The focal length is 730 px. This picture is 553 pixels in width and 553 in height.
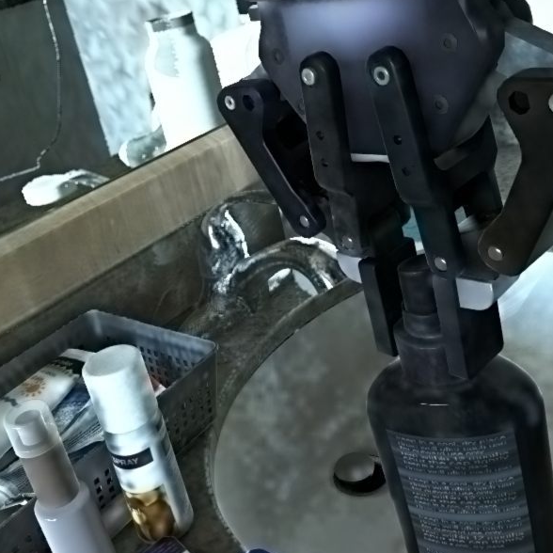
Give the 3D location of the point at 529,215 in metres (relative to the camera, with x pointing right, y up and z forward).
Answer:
(0.062, 0.015, 0.181)

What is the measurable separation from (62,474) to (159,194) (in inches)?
12.71

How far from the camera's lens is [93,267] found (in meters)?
0.608

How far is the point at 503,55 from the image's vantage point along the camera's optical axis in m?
0.175

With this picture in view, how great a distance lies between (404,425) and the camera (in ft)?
0.816

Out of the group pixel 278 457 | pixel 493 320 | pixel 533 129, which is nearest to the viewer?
pixel 533 129

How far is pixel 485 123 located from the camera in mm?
209

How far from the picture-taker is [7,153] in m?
0.550

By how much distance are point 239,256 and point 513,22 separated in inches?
18.87

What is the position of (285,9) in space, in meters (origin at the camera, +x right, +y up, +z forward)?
(0.003, 0.077, 0.208)

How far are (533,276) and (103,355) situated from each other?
45.3 cm

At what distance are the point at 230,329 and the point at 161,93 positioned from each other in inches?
8.79

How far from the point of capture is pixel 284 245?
59.4cm

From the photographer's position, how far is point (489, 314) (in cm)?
23.3

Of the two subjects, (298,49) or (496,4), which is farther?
(298,49)

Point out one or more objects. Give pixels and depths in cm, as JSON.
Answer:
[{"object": "white capped small bottle", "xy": [141, 487], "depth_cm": 42.1}, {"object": "black bottle", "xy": [478, 469], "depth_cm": 24.8}]

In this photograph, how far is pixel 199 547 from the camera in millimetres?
433

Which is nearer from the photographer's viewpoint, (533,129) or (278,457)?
(533,129)
